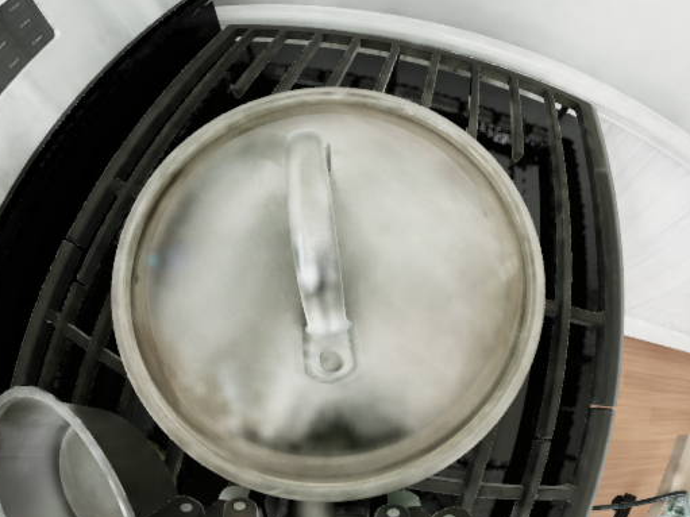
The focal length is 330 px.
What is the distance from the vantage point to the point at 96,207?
0.834 ft

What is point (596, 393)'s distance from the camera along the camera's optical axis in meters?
0.19

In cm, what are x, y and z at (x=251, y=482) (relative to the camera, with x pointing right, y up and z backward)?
(-3.3, -8.0, -9.4)

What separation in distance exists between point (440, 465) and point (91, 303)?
1.171 ft

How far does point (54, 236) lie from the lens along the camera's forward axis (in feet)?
0.83

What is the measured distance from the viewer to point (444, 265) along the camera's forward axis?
0.12 meters

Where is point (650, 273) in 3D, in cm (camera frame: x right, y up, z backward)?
(93.8, -5.9, -69.5)

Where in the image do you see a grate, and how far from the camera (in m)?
[606, 350], 0.201 m

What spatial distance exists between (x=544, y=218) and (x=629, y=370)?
55.63 inches

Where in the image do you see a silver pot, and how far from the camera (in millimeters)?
[435,126], 155 millimeters

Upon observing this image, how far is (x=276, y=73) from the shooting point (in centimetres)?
38.6

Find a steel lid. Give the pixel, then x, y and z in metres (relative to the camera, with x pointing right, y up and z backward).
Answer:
(266, 290), at (-0.028, -0.012, -0.114)

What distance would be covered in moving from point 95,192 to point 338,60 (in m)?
0.34

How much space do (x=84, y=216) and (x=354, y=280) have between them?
0.981ft

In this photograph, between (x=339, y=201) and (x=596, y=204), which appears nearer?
(x=339, y=201)

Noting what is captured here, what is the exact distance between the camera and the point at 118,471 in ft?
0.39

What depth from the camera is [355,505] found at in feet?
0.71

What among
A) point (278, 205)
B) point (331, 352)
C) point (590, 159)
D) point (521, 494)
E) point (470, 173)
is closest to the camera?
point (331, 352)

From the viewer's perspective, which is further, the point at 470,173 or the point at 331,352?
the point at 470,173

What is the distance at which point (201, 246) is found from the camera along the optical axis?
12.4cm
